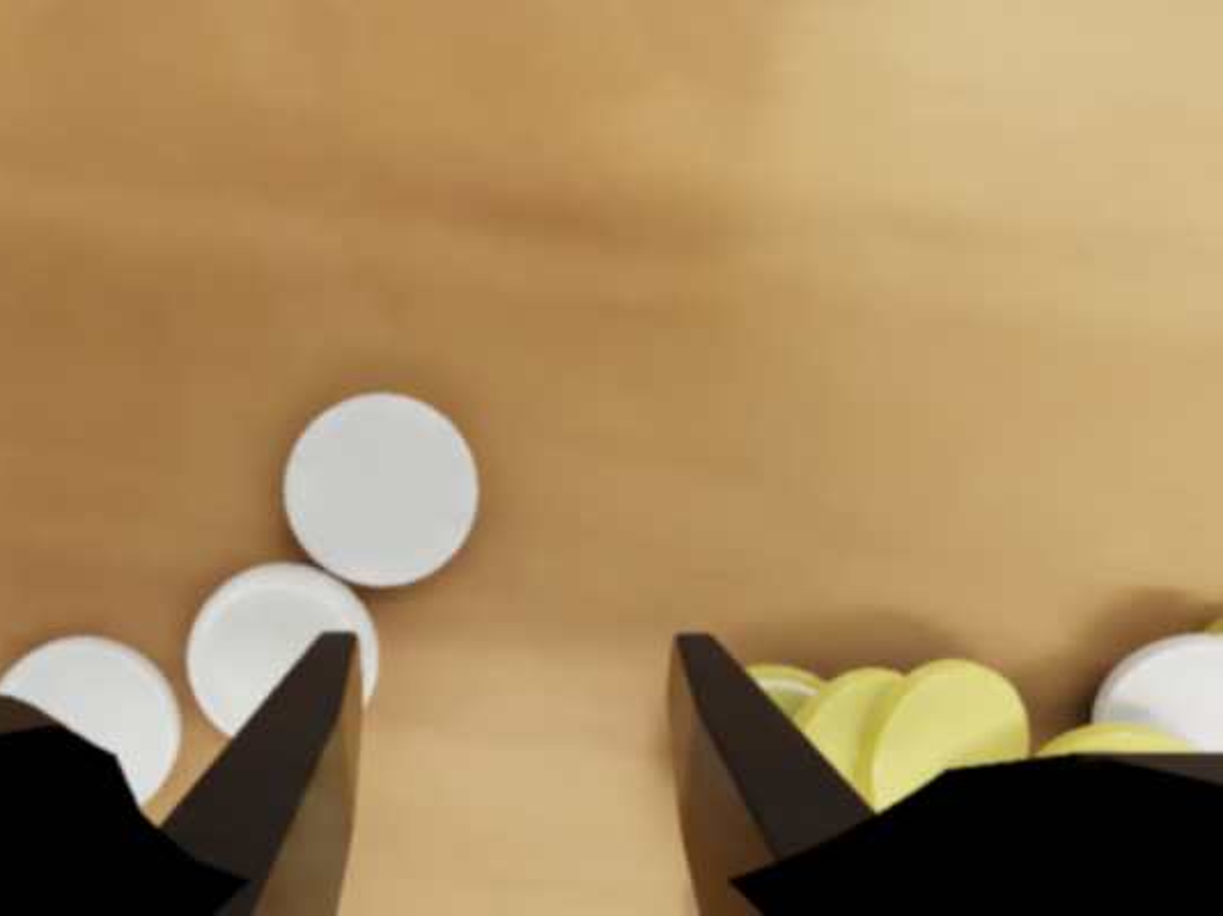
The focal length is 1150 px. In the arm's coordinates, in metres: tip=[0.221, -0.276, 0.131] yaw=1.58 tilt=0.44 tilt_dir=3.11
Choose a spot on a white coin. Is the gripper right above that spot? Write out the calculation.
White coin: at (398, 464)
Where the gripper would land: (502, 575)
Error right in the image ≈ -0.016 m
Error up in the image ≈ 0.018 m
Image right, in the arm's axes = (cos(yaw), sin(yaw)) = (cos(1.58), sin(1.58)) = (-0.009, 1.000)
Image up, in the arm's axes = (-sin(yaw), cos(yaw)) = (-1.000, -0.009)
Move = error right × image right + error up × image up = -0.016 × (-0.009, 1.000) + 0.018 × (-1.000, -0.009) = (-0.018, -0.016) m
Goal = tip + move = (0.221, -0.276) + (-0.018, -0.016) = (0.203, -0.292) m
Distance to move = √((-0.018)² + (-0.016)²) = 0.024 m
Lined up (within 0.02 m)? 0.024 ≥ 0.02, so no
